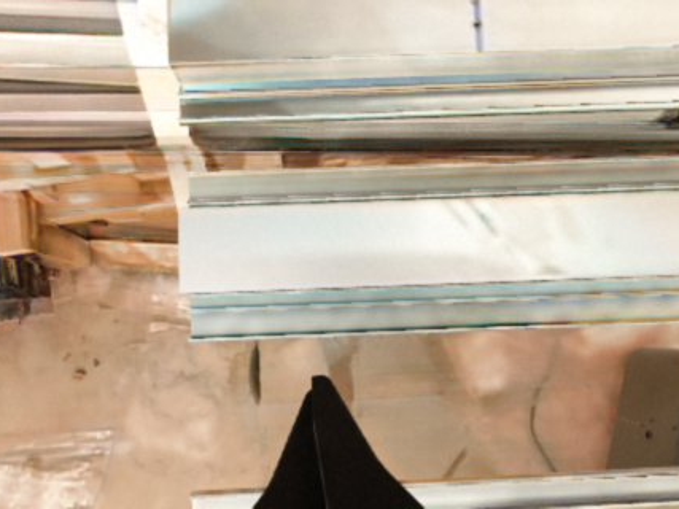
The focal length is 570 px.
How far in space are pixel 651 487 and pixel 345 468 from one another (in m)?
0.277

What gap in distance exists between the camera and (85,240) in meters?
1.124

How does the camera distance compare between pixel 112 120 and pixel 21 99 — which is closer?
pixel 21 99

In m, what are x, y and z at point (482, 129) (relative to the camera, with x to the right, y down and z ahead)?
(0.150, -0.131, 0.610)

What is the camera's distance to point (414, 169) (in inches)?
11.70

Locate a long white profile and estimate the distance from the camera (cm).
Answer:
(279, 271), 26.4 cm

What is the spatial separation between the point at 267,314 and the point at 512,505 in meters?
0.151

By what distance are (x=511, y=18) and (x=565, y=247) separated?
4.52 inches

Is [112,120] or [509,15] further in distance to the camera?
[112,120]

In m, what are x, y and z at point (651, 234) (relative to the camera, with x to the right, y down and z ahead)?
(0.146, -0.009, 0.276)

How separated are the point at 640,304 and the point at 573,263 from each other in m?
0.055

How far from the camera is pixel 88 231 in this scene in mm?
1149

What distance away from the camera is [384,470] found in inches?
2.85

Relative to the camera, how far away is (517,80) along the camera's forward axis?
302 millimetres

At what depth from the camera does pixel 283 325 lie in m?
0.286

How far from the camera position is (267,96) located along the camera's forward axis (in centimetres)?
29.9

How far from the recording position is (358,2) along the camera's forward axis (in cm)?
28.1

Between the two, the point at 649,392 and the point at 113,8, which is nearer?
the point at 113,8
